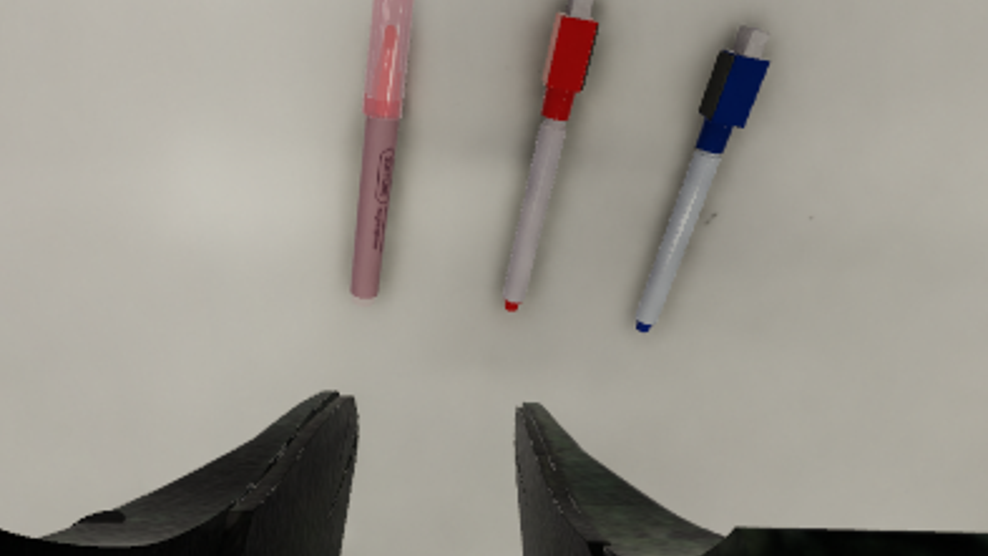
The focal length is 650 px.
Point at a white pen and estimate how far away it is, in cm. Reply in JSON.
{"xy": [556, 134], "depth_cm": 22.3}
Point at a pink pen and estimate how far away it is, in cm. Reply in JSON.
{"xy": [373, 212], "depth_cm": 23.6}
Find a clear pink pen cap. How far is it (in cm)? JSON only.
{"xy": [388, 54], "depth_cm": 20.8}
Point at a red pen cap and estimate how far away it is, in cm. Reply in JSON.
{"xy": [556, 79], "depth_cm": 21.1}
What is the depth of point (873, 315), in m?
0.267
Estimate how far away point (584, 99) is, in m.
0.227
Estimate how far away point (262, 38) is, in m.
0.219
